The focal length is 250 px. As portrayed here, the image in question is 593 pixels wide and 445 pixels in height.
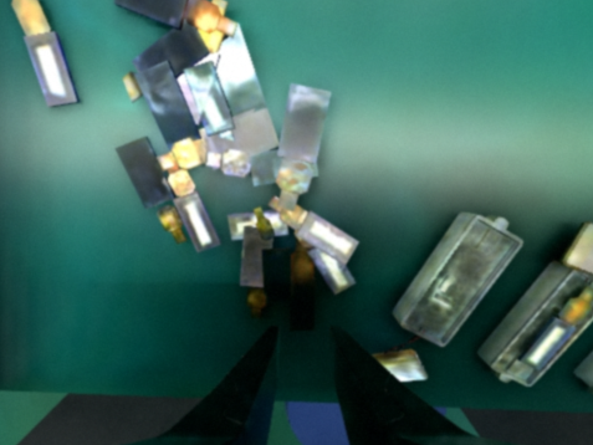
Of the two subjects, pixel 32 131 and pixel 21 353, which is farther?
pixel 21 353

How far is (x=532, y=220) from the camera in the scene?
0.372ft

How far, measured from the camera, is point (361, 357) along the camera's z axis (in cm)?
7.9

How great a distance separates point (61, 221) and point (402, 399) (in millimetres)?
149

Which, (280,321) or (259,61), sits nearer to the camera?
(259,61)

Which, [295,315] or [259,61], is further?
[295,315]

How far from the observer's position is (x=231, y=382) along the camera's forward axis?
0.219 feet

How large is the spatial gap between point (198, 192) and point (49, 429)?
36.9 centimetres

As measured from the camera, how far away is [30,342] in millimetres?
124

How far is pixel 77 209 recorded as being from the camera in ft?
0.360

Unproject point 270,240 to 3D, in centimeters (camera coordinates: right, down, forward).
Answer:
(-1.2, 0.8, 11.0)

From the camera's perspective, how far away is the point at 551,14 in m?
0.097

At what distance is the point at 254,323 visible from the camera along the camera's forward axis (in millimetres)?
123

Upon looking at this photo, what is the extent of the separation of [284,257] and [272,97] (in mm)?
67

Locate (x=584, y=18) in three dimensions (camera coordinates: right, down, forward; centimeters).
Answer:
(10.9, -7.7, 9.7)

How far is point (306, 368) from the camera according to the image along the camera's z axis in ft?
0.423

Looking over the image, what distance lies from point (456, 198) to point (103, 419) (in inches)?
16.29
